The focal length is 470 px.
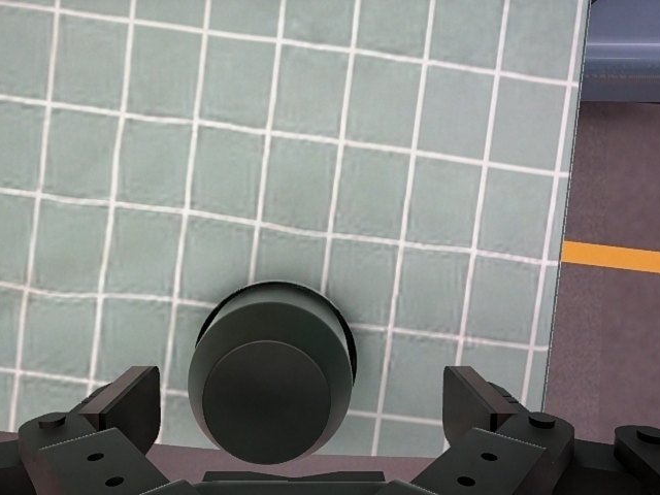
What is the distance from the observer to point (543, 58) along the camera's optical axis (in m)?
0.257

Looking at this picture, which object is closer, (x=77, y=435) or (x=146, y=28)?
(x=77, y=435)

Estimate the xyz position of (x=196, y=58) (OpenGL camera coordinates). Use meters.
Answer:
(-0.070, 0.100, -0.246)

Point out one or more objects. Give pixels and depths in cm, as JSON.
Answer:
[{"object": "black round container", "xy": [276, 365], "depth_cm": 18.3}]

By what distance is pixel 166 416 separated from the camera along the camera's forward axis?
0.253m

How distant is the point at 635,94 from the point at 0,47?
960 mm

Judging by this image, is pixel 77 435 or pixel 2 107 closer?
pixel 77 435

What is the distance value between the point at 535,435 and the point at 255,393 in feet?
0.376

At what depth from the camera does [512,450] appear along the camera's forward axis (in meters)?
0.078

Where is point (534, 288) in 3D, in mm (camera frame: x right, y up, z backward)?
(111, -22, -262)

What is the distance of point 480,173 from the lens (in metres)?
0.258

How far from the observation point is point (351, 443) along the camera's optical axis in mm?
260

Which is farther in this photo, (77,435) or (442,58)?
(442,58)

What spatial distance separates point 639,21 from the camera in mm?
731

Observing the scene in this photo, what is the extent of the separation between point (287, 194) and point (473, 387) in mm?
157

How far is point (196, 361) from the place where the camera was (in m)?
0.196

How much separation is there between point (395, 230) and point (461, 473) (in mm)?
192

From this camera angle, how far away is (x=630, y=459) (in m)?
0.089
